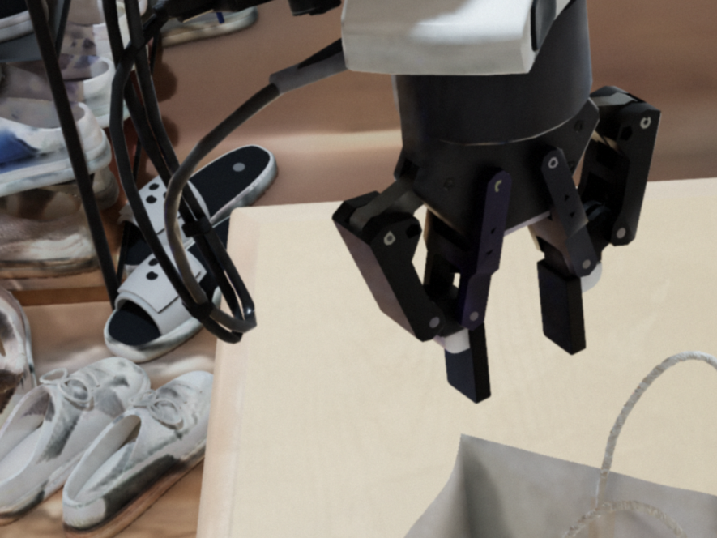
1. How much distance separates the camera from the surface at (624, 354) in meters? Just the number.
1.43
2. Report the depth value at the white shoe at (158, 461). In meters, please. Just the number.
2.38
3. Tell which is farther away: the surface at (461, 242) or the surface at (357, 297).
surface at (357, 297)
